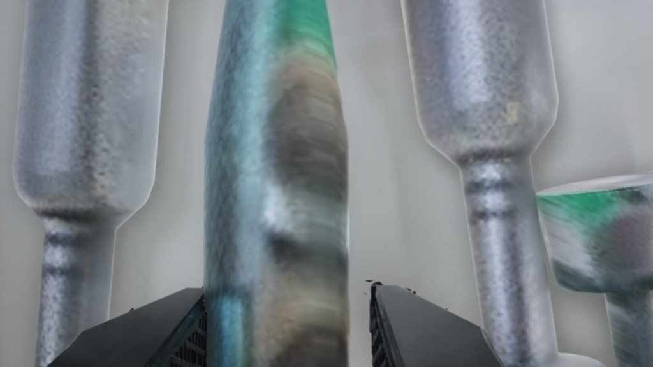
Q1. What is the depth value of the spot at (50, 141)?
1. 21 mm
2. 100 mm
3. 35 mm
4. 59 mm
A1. 2. 100 mm

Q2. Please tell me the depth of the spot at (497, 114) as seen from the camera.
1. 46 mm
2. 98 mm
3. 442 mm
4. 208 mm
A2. 2. 98 mm

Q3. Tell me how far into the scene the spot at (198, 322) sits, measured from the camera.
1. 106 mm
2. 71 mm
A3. 2. 71 mm

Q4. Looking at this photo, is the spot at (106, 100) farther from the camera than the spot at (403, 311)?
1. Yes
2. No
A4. 1. Yes

